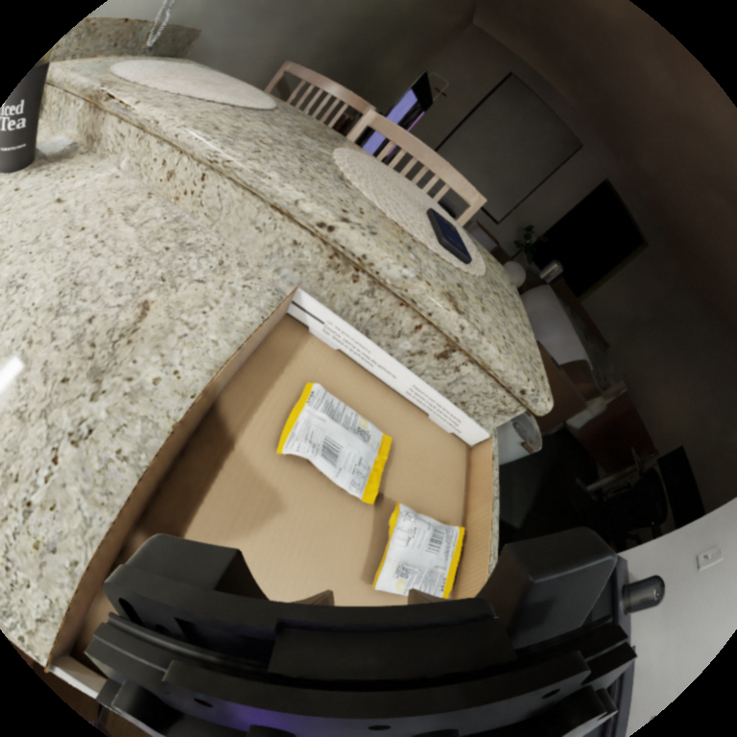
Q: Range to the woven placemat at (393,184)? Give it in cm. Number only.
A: 54.3
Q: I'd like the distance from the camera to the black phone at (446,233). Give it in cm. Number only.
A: 49.2
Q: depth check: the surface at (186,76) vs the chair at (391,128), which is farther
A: chair at (391,128)
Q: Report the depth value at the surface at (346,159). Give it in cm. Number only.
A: 46.9
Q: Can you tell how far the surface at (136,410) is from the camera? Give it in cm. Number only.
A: 19.9
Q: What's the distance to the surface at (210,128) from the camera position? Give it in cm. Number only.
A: 27.7
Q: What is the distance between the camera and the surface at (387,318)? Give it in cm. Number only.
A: 39.3
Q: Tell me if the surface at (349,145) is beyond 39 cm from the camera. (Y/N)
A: Y.
